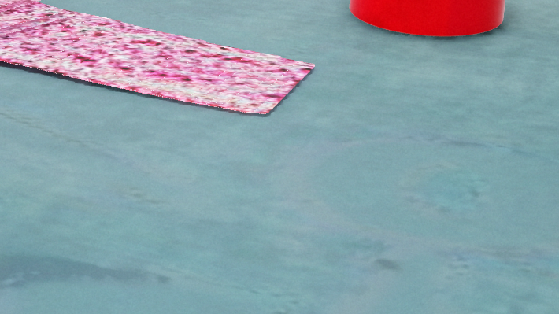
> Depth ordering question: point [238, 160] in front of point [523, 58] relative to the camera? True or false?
true
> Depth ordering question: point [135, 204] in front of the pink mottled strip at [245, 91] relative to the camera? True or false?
true
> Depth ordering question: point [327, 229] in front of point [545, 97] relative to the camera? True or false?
true
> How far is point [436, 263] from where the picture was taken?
~0.556 m
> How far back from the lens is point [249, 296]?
~0.523 m
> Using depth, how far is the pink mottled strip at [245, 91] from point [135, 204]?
~0.148 m
